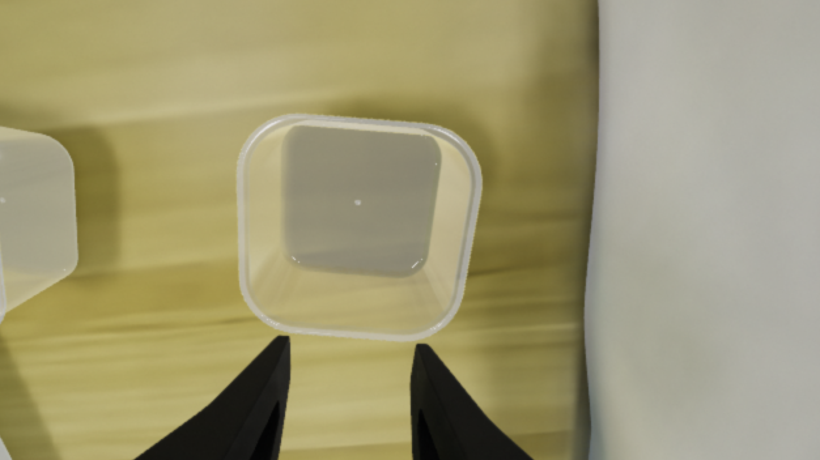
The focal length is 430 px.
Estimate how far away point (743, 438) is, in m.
0.15
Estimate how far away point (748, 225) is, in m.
0.14
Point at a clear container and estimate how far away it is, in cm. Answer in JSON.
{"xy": [385, 192], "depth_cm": 21.3}
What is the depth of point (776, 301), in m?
0.13
